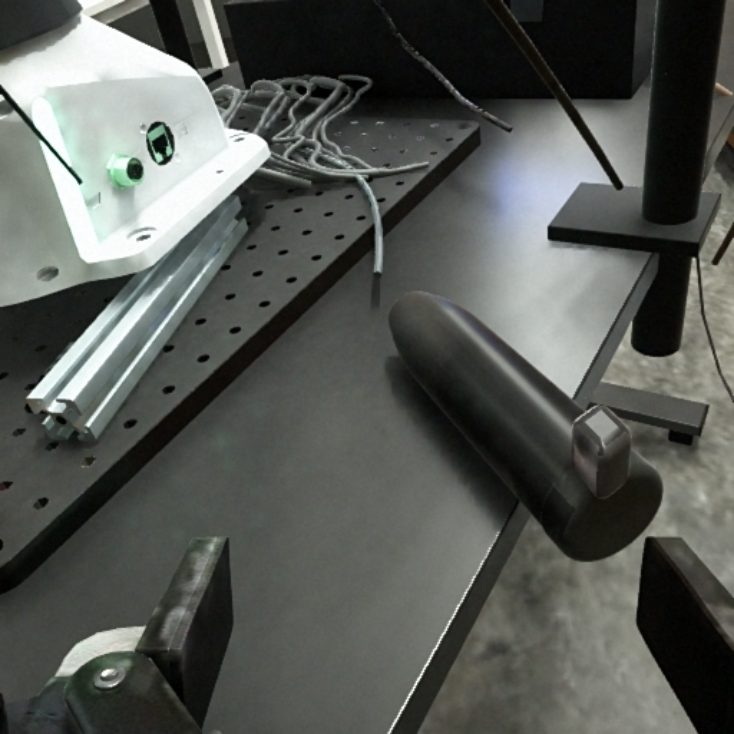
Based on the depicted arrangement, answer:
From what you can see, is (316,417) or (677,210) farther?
(677,210)

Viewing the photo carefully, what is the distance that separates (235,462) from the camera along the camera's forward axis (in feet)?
1.002

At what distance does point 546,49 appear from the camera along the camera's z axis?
565 mm

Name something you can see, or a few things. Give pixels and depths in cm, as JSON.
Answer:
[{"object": "black cylinder", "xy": [515, 427], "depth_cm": 24.2}]

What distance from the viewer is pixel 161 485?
0.991ft

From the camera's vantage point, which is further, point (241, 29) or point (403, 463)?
point (241, 29)

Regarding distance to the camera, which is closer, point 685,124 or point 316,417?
point 316,417

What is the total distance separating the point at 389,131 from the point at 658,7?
260 mm

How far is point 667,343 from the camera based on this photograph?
428mm

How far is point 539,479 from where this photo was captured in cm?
22.8

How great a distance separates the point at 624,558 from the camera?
3.748 ft

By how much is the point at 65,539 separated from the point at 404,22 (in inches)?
20.51

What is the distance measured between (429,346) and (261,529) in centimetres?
10.1

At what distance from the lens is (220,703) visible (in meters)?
0.220

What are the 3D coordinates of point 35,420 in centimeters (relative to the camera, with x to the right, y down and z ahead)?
(-15.9, 2.6, 33.2)

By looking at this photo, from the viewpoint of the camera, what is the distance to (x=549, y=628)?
106.8 cm

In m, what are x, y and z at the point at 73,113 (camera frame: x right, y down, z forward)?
(-0.138, -0.119, 0.327)

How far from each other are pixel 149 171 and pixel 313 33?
0.362 metres
